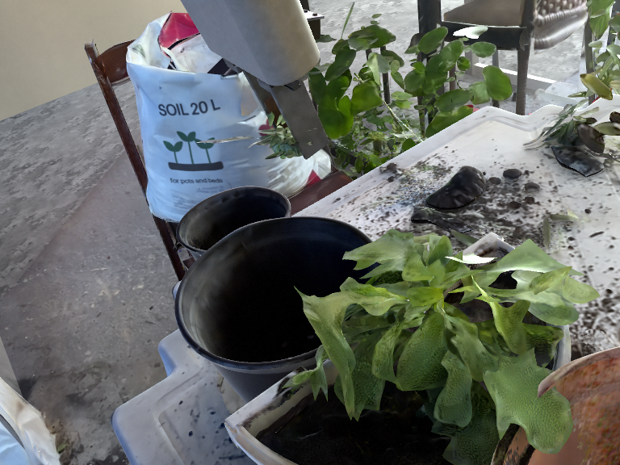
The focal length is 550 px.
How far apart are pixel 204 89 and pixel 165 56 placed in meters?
0.225

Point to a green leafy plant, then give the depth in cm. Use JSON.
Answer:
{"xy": [473, 416], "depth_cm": 24.5}

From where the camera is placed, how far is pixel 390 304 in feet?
0.841

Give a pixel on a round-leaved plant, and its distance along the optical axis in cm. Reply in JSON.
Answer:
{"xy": [343, 113], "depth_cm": 135.0}

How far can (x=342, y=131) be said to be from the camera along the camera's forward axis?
1.364m

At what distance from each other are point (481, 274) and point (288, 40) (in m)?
0.202

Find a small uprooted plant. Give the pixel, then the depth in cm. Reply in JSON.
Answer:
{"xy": [571, 132], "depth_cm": 59.5}

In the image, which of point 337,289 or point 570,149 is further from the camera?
point 570,149

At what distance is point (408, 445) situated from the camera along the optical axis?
0.270 m

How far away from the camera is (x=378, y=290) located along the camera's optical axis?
10.10 inches

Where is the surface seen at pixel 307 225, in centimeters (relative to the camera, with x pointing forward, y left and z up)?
(42.3, 0.2, 0.5)

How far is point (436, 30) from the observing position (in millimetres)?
1224

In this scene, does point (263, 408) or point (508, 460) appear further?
point (263, 408)

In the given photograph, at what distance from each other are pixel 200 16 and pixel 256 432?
31.2 cm

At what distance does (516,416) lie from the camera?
0.222 m

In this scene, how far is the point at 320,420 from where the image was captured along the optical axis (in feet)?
0.961

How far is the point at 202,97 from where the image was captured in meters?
0.971

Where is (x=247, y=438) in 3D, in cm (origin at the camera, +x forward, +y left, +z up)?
(27.7, 3.1, -10.4)

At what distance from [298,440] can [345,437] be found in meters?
0.024
